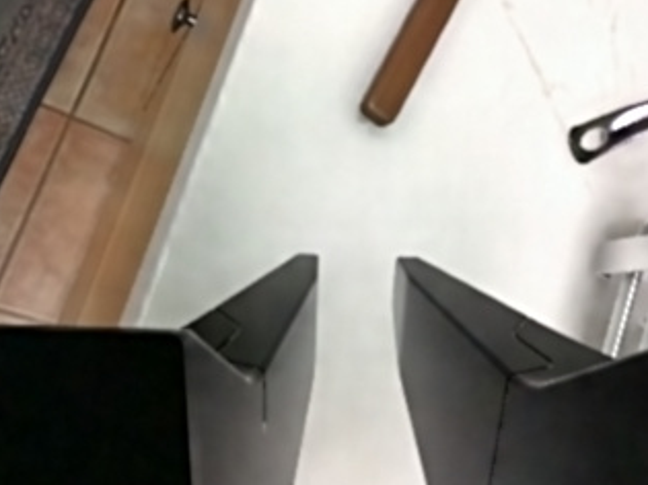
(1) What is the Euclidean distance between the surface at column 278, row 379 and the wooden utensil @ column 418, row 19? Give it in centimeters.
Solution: 18.5cm
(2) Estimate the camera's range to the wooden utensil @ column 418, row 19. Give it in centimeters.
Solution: 21.5cm
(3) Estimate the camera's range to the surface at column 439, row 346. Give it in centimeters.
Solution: 7.7cm
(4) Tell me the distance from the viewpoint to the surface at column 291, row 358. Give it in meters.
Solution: 0.071m
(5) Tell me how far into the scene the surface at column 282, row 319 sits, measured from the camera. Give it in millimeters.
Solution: 70mm
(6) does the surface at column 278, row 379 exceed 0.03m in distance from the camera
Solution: yes
